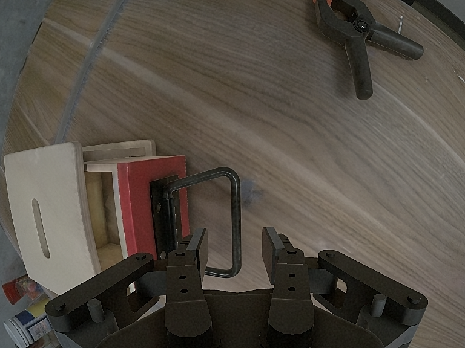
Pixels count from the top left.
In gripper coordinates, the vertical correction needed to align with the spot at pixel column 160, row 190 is 0.03 meters up.
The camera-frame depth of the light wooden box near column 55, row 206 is 0.16 meters.
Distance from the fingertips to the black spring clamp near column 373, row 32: 0.21 meters.
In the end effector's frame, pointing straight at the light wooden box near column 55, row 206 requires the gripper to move up.
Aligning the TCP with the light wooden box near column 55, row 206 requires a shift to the left.
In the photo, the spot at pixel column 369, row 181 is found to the right of the gripper.
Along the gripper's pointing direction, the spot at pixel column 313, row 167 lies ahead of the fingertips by 0.07 meters.
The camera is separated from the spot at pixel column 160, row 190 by 0.18 meters.
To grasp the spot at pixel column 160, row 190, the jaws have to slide left.
